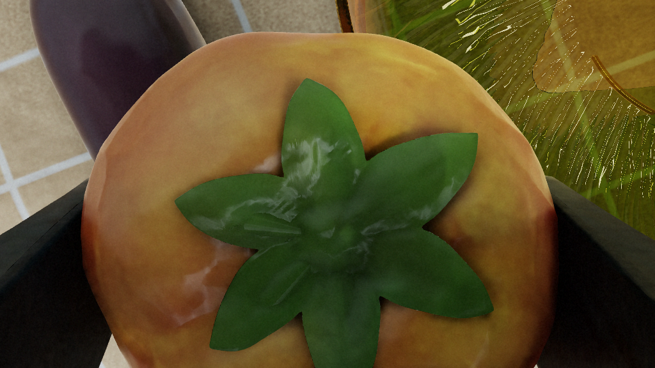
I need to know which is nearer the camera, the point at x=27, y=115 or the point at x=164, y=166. The point at x=164, y=166.
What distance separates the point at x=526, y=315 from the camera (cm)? About 10 cm.
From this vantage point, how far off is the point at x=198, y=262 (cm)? About 9 cm.
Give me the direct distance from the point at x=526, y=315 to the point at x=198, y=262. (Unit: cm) About 5 cm.
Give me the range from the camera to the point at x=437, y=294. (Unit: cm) About 9 cm.
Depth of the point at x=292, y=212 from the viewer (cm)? About 9 cm.
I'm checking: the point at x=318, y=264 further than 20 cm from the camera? Nope.
